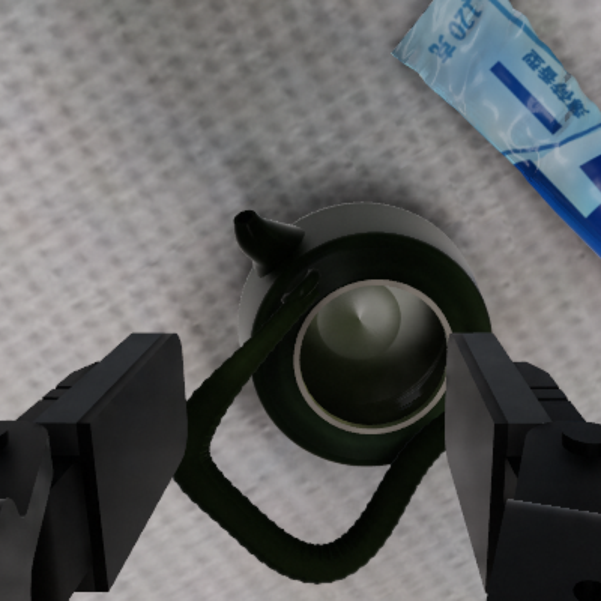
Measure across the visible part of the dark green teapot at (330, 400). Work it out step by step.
Physical size ≈ 13.2 cm
Edges: (285, 575), (381, 204)
Size in the image = √((381 - 285)² + (575 - 204)²) = 383 px
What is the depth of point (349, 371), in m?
0.29
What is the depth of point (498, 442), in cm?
7.7
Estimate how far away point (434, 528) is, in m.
0.32
